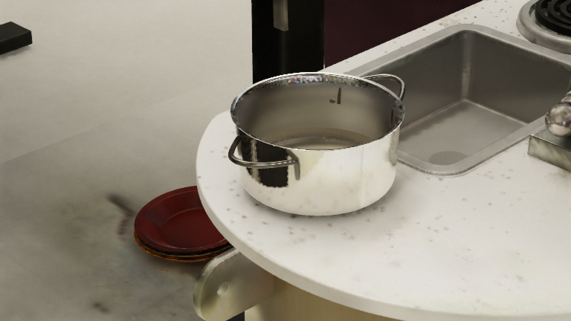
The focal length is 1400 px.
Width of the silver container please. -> About 11.9 cm
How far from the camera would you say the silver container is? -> About 110.8 cm
